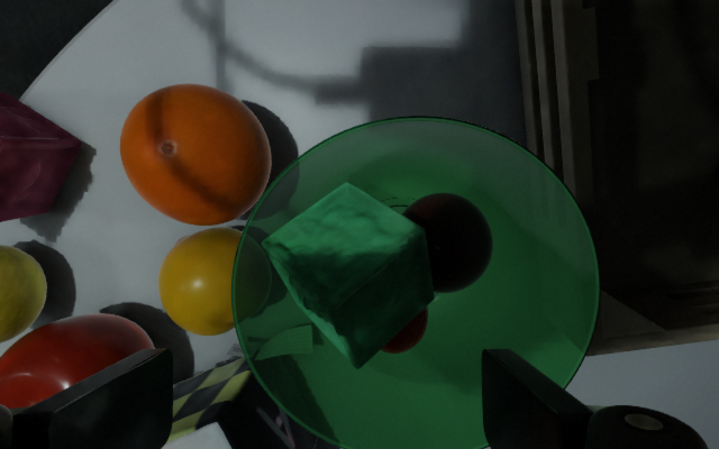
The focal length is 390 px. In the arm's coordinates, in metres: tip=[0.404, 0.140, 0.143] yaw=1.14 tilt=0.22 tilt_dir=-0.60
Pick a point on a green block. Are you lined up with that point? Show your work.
Green block: pixel (370, 289)
Where the gripper would land: (343, 301)
Offset right in the image ≈ 0.010 m
Offset up in the image ≈ 0.001 m
Image right, in the arm's axes = (cos(yaw), sin(yaw)) = (cos(1.14), sin(1.14)) = (0.418, 0.909)
Image up, in the arm's axes = (-sin(yaw), cos(yaw)) = (-0.909, 0.418)
Move = offset right × image right + offset up × image up = 0.010 × (0.418, 0.909) + 0.001 × (-0.909, 0.418) = (0.003, 0.010) m
Goal = tip + move = (0.404, 0.140) + (0.003, 0.010) = (0.407, 0.150) m
Distance to move = √(0.003² + 0.010²) = 0.010 m
Lined up (within 0.02 m)? 0.010 < 0.02, so yes
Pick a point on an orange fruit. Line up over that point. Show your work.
Orange fruit: pixel (205, 179)
Where the gripper would land: (343, 301)
Offset right in the image ≈ -0.063 m
Offset up in the image ≈ 0.047 m
Image right, in the arm's axes = (cos(yaw), sin(yaw)) = (cos(1.14), sin(1.14)) = (0.418, 0.909)
Image up, in the arm's axes = (-sin(yaw), cos(yaw)) = (-0.909, 0.418)
Move = offset right × image right + offset up × image up = -0.063 × (0.418, 0.909) + 0.047 × (-0.909, 0.418) = (-0.069, -0.038) m
Goal = tip + move = (0.404, 0.140) + (-0.069, -0.038) = (0.335, 0.102) m
Distance to move = √((-0.069)² + (-0.038)²) = 0.079 m
Lined up before the move (within 0.02 m)? 0.079 ≥ 0.02, so no
